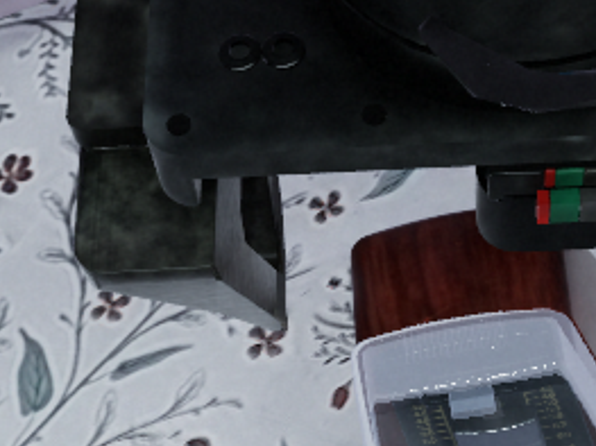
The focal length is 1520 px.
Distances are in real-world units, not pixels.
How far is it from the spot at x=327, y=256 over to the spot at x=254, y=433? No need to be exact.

0.07m

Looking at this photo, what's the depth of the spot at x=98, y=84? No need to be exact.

0.24m

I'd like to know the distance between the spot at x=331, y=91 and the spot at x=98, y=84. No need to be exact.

0.05m

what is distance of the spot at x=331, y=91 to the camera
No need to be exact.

0.21m

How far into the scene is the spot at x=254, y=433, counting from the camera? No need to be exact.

0.49m

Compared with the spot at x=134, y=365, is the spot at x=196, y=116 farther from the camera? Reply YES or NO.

NO

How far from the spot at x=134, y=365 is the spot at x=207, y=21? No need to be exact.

0.32m

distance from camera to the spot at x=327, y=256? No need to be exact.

0.52m

